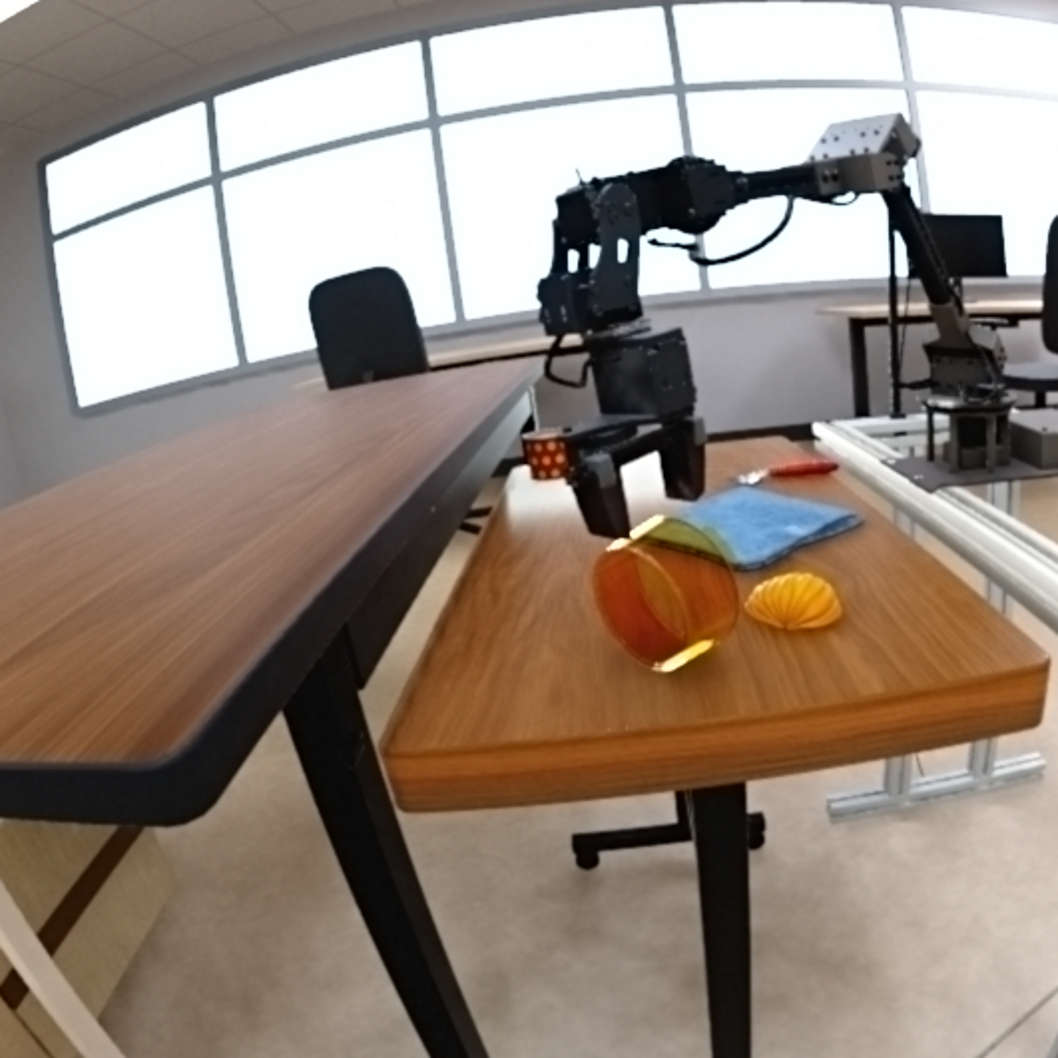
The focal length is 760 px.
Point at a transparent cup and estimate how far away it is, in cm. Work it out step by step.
Location: (658, 598)
Endpoints: (636, 530), (703, 651)
Size in pixels = sqrt((703 - 636)^2 + (651 - 530)^2) = 138 px
Physical size ≈ 7.9 cm
Depth = focal length * physical size / size in pixels = 760 * 7.9 / 138 = 43.5 cm
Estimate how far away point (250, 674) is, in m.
0.245
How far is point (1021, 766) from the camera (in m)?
1.171
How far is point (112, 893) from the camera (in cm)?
97.5
